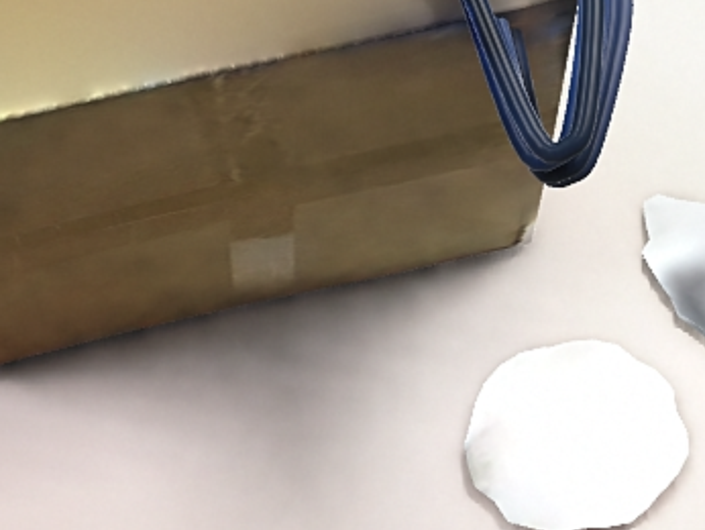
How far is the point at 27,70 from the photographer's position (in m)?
0.985

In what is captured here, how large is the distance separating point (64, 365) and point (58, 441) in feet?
0.182

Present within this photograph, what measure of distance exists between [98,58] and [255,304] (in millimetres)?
285

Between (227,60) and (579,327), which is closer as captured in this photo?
(227,60)

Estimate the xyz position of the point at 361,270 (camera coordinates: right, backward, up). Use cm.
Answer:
(0.6, -122.1, -0.3)

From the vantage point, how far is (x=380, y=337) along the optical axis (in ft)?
3.986

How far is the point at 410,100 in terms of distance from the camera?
106.3 centimetres

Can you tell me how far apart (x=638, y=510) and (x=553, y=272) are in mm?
183

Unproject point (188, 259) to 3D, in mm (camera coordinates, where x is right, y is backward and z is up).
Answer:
(-105, -1152, 3)

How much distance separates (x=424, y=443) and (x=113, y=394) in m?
0.209

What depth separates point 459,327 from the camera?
1.219 m

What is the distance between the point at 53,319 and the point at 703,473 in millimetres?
430

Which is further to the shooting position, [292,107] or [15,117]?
[292,107]

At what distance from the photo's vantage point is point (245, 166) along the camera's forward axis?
1075mm

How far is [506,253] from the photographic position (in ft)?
4.097

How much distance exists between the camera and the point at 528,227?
1.231 m

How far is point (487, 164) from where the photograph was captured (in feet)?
3.758

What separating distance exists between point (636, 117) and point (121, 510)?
467 mm

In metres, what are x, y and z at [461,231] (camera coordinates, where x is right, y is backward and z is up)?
(0.073, -1.211, 0.023)

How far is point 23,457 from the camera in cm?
116.7

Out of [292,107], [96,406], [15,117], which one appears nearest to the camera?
[15,117]

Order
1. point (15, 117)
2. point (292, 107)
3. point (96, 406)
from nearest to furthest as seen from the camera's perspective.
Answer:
point (15, 117) < point (292, 107) < point (96, 406)
